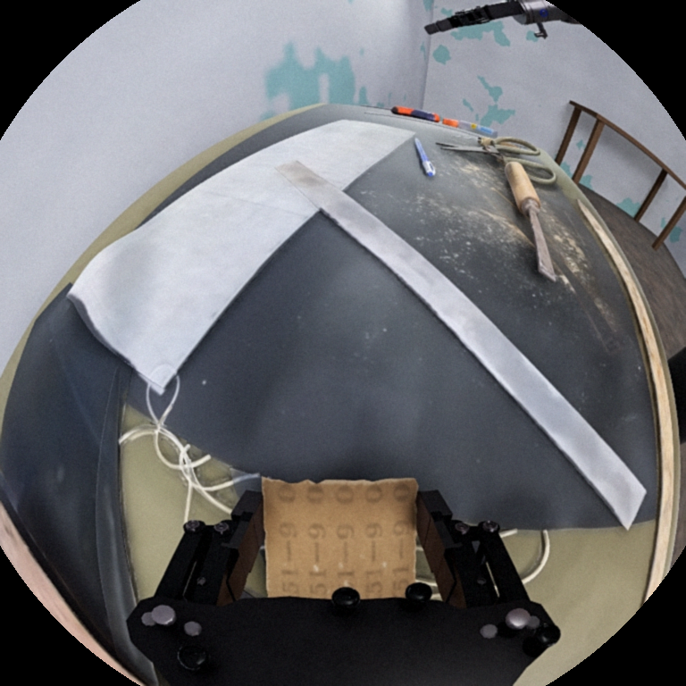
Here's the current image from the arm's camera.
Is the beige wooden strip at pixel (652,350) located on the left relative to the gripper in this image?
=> No.
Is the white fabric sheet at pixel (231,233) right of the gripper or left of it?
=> I'm going with left.
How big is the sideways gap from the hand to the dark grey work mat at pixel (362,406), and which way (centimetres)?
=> That's 1.1 cm right.
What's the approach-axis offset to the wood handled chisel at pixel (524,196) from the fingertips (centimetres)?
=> It's 15.4 cm.
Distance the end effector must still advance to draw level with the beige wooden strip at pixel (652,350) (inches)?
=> Looks like 1.7 in.
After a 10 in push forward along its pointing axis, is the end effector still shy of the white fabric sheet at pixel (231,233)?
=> No.
